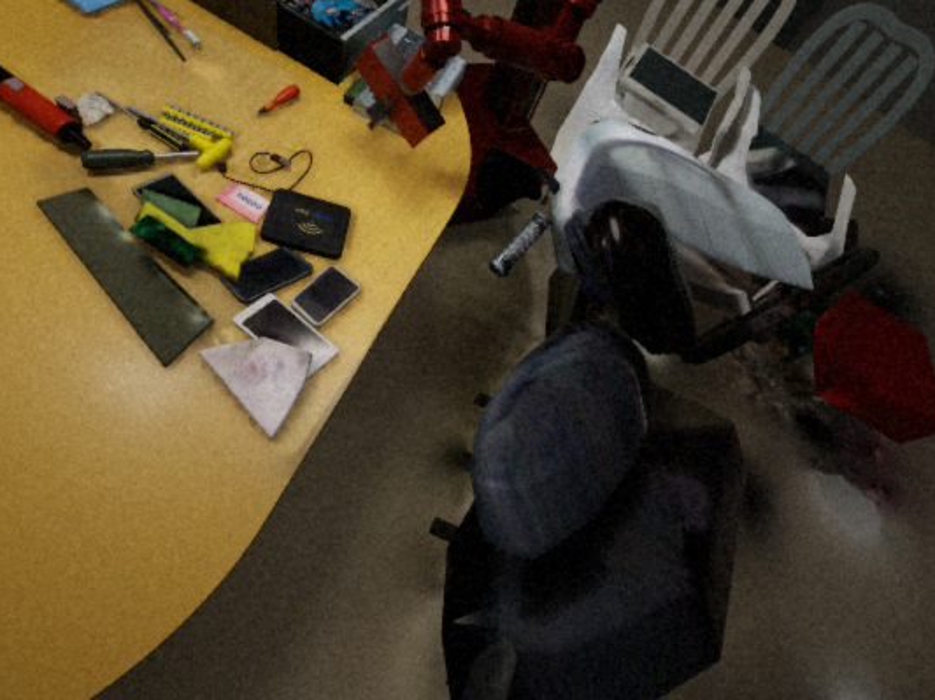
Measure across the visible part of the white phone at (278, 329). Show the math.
True size ≈ 14.1 cm
Endpoints: (249, 305), (322, 366)
Size in the image = √((322 - 249)² + (366 - 305)²) = 95 px
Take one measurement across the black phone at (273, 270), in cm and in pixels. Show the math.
True size ≈ 11.9 cm
Endpoints: (230, 291), (301, 257)
Size in the image = √((301 - 230)² + (291 - 257)²) = 79 px
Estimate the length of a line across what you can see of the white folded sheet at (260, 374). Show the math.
True size ≈ 10.1 cm
Endpoints: (235, 396), (293, 347)
Size in the image = √((293 - 235)² + (396 - 347)²) = 76 px
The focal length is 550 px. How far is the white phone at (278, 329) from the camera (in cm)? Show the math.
Distance = focal length · true size / size in the image = 550 · 14.1 / 95 = 81.6 cm
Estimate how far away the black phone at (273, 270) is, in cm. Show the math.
Distance = focal length · true size / size in the image = 550 · 11.9 / 79 = 82.8 cm
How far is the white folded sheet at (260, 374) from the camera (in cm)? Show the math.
Distance = focal length · true size / size in the image = 550 · 10.1 / 76 = 73.1 cm
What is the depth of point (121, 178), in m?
0.849
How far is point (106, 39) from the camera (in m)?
0.959
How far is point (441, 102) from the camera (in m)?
1.130
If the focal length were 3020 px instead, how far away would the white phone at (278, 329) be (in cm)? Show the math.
Distance = focal length · true size / size in the image = 3020 · 14.1 / 95 = 448.2 cm
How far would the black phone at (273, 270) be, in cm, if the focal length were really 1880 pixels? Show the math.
Distance = focal length · true size / size in the image = 1880 · 11.9 / 79 = 283.2 cm
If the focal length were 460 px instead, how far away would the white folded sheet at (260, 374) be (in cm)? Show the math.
Distance = focal length · true size / size in the image = 460 · 10.1 / 76 = 61.1 cm
